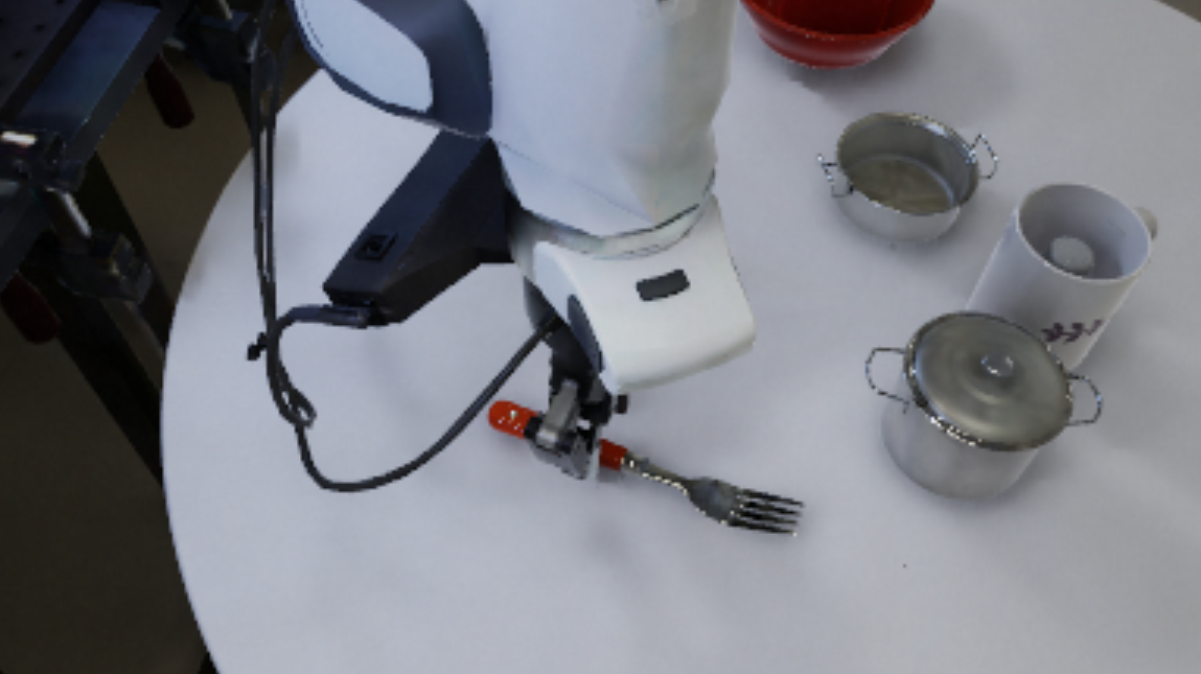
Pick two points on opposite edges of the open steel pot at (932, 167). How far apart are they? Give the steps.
Physical span: about 10.1 cm
Edges: (857, 119), (956, 217)
Span in the image = sqrt((956 - 857)^2 + (217 - 119)^2) = 139 px
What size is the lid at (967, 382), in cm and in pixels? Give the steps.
Physical span: about 9.3 cm
Edges: (909, 382), (1071, 382)
Span in the image = 1071 - 909 = 162 px
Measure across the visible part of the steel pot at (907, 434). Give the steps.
Physical span: about 10.5 cm
Edges: (865, 377), (1003, 488)
Span in the image = sqrt((1003 - 865)^2 + (488 - 377)^2) = 177 px
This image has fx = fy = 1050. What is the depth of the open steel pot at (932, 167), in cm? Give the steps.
Depth = focal length * physical span / span in the image = 1050 * 10.1 / 139 = 76.3 cm
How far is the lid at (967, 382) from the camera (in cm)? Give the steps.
Depth = focal length * physical span / span in the image = 1050 * 9.3 / 162 = 60.3 cm
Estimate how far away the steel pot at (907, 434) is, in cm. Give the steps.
Depth = focal length * physical span / span in the image = 1050 * 10.5 / 177 = 62.3 cm
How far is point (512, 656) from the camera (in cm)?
55.7
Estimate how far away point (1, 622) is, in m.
1.294
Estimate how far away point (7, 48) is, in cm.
61.9
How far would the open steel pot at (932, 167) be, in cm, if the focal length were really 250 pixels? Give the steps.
Depth = focal length * physical span / span in the image = 250 * 10.1 / 139 = 18.2 cm
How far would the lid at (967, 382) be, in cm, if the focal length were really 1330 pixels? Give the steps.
Depth = focal length * physical span / span in the image = 1330 * 9.3 / 162 = 76.4 cm
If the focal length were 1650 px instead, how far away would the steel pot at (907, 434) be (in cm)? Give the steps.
Depth = focal length * physical span / span in the image = 1650 * 10.5 / 177 = 97.9 cm
